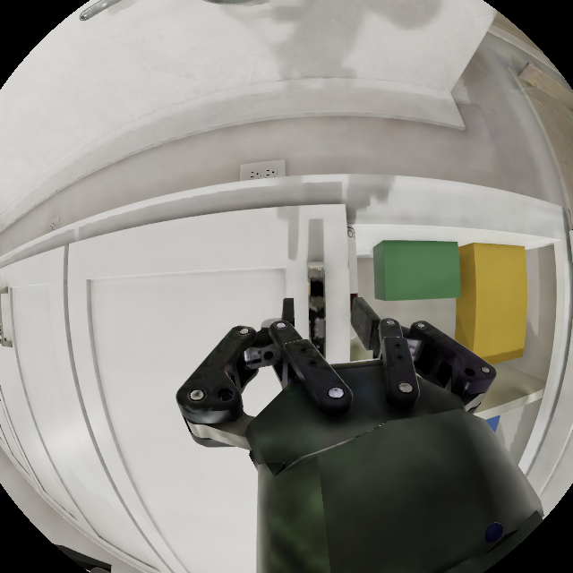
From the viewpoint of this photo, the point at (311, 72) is 48.0 centimetres away.
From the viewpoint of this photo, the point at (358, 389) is 8.2 centimetres away.
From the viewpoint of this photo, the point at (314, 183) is 22.5 centimetres away.
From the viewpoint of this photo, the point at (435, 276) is 28.2 centimetres away.
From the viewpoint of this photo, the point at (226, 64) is 43.0 centimetres away.
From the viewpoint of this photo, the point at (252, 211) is 21.1 centimetres away.
